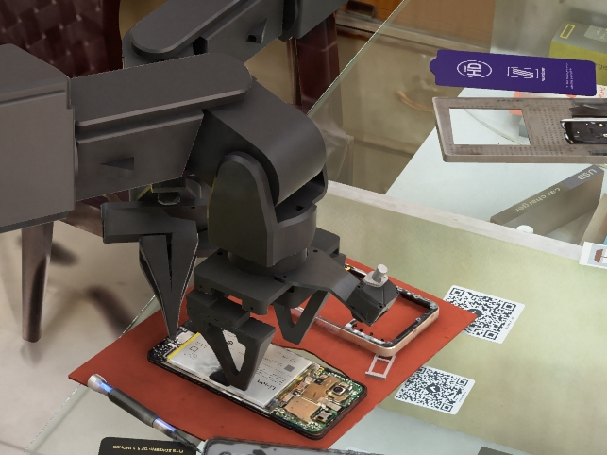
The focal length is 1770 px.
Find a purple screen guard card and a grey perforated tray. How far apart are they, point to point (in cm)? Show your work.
Purple screen guard card: pixel (524, 79), depth ≈ 174.2 cm
Grey perforated tray: pixel (559, 150), depth ≈ 162.5 cm
Difference in the image plane ≈ 7.9 cm
Depth difference = 174.2 - 162.5 = 11.7 cm
Straight-line distance = sqrt(difference in the image plane^2 + depth difference^2) = sqrt(7.9^2 + 11.7^2) = 14.1 cm
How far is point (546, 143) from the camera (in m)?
1.634
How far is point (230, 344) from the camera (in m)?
1.378
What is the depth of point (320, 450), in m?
1.288
